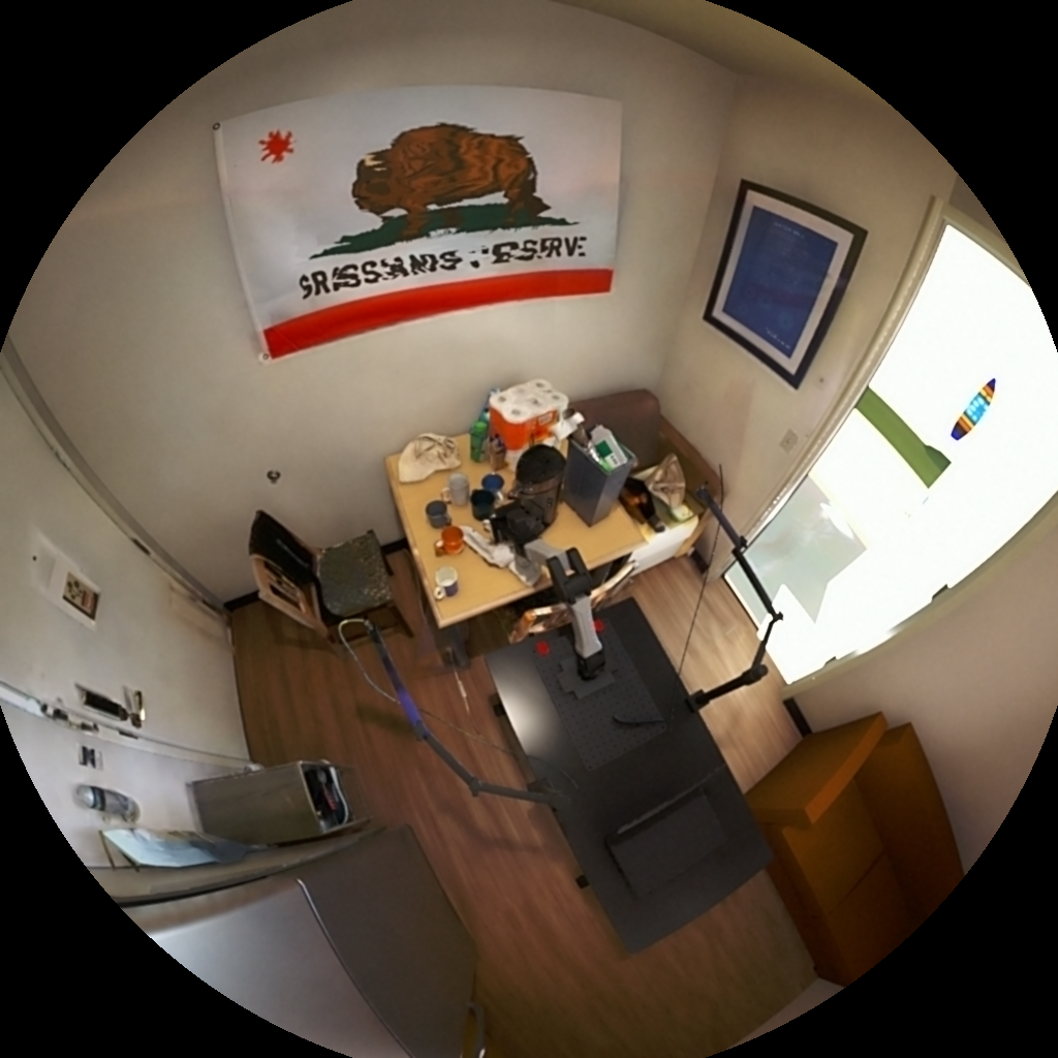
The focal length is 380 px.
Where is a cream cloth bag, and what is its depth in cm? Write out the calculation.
Pixel: (412, 467)
Edge pixels: (398, 460), (458, 451)
Span in the image = sqrt((458 - 398)^2 + (460 - 451)^2) = 61 px
True span: about 27.9 cm
Depth = focal length * true span / span in the image = 380 * 27.9 / 61 = 173.8 cm
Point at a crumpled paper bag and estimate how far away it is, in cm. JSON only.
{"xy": [672, 494], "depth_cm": 197.5}
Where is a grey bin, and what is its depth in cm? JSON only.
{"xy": [586, 474], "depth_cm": 139.5}
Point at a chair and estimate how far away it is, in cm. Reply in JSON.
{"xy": [345, 583], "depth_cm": 167.4}
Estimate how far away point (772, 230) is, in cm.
103.9
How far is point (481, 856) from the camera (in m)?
1.374
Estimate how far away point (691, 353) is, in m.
1.824
